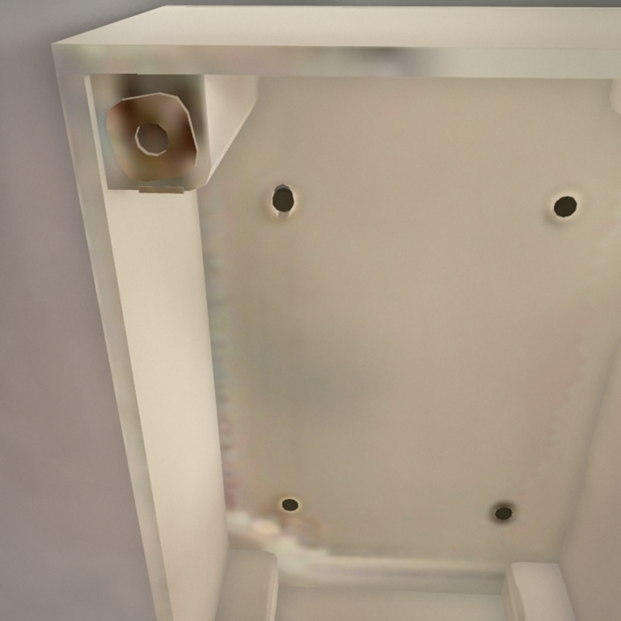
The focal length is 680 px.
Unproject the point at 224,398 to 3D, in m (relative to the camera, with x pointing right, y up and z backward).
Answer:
(-0.014, -0.014, -0.112)

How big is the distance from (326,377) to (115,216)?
5.4 centimetres

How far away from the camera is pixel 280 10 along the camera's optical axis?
0.08 metres

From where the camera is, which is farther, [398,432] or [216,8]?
[398,432]

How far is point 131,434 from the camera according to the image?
73mm

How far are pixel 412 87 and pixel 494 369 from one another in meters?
0.05

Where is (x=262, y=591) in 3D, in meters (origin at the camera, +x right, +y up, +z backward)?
(-0.009, -0.051, -0.123)

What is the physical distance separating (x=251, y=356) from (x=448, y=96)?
0.05 meters

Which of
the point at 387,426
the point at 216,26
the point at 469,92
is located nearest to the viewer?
the point at 216,26

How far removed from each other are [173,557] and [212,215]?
0.05 metres

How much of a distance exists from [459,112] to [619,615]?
3.01 inches

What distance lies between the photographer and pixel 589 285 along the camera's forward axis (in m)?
0.10

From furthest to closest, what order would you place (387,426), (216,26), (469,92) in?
1. (387,426)
2. (469,92)
3. (216,26)

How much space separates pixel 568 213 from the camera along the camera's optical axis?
0.09 m

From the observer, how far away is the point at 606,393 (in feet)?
0.35

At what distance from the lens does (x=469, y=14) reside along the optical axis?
0.241 ft

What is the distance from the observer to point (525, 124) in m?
0.09

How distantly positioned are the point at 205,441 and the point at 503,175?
5.9 centimetres

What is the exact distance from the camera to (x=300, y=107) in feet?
0.29

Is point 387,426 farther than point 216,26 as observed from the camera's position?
Yes

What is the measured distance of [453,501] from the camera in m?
0.12

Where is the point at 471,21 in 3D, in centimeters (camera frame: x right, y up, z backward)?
(1.6, 2.9, -6.8)

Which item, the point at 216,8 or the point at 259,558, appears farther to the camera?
the point at 259,558
